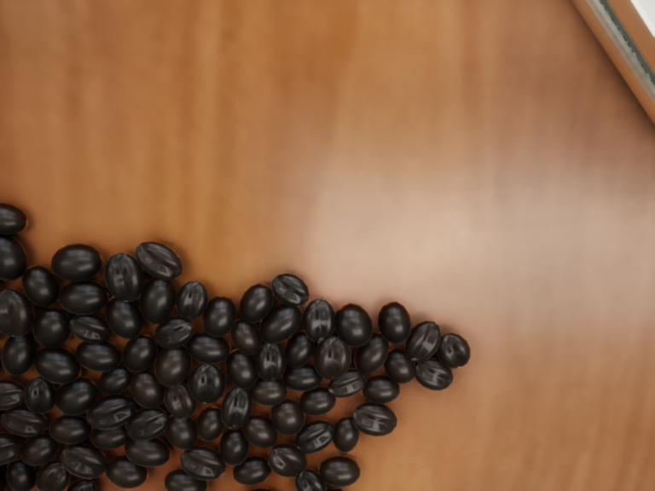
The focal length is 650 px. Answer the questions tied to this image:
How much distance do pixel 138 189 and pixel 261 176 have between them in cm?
2.4

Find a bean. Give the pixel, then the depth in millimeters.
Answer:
(107, 441), 141 millimeters

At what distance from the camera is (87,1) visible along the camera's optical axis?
0.116m

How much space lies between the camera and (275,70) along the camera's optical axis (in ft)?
0.406

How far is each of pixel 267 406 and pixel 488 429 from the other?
53mm

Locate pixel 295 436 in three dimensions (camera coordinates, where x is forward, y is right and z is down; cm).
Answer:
(14.7, -0.7, 4.3)

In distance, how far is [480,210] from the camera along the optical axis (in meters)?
0.137

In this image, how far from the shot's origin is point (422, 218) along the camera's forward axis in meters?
0.136

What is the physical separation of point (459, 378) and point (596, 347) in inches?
1.30

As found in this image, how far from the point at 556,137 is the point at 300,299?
0.063m

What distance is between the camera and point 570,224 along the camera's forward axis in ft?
0.460

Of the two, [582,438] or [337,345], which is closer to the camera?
[337,345]

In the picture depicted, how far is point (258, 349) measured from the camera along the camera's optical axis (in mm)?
139

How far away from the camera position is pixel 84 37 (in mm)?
118

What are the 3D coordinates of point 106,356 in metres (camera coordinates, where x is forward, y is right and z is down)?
(0.134, -0.046, 0.023)

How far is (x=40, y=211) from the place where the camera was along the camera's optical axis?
12.8 cm

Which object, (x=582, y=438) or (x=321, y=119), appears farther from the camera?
(x=582, y=438)
